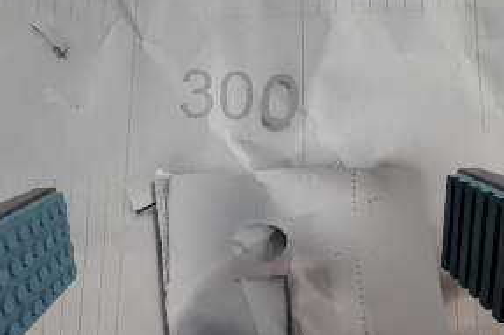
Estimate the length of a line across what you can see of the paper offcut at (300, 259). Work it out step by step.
Actual span ≈ 14.5 cm
Edges: (163, 267), (433, 253)
Apparent span = √((433 - 163)² + (267 - 253)²) = 270 px
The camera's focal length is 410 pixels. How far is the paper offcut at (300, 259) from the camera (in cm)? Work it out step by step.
Depth = focal length · actual span / apparent span = 410 · 14.5 / 270 = 22.0 cm
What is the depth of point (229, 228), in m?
0.227
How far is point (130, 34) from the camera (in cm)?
25.0
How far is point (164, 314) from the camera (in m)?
0.223
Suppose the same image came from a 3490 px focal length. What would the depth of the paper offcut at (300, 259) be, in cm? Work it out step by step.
Depth = focal length · actual span / apparent span = 3490 · 14.5 / 270 = 187.4 cm
